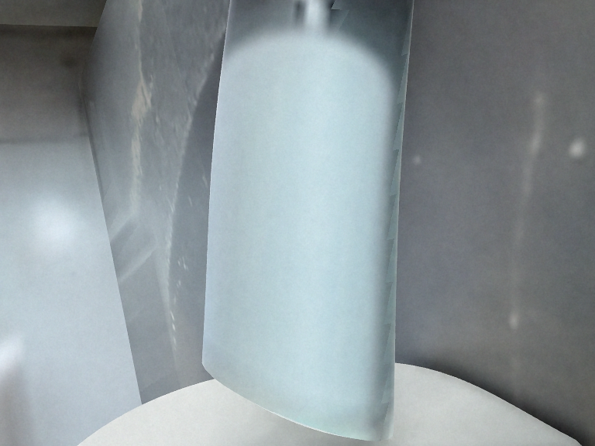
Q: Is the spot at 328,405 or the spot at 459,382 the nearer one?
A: the spot at 328,405
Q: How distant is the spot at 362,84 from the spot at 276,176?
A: 0.016 metres
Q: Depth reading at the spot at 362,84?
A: 0.082 metres
